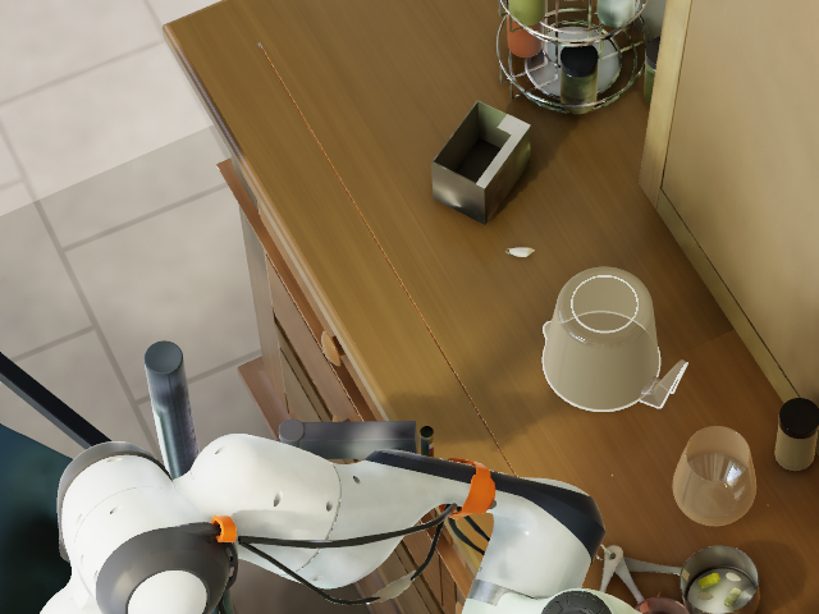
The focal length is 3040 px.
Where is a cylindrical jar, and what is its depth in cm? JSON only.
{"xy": [797, 456], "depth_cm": 326.0}
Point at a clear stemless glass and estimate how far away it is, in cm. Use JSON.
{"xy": [708, 488], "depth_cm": 317.2}
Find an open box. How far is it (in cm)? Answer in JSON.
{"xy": [484, 178], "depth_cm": 341.3}
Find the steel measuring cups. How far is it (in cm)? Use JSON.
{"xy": [690, 574], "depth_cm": 321.8}
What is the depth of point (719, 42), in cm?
313.2
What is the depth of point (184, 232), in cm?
452.4
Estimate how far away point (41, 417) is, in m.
4.37
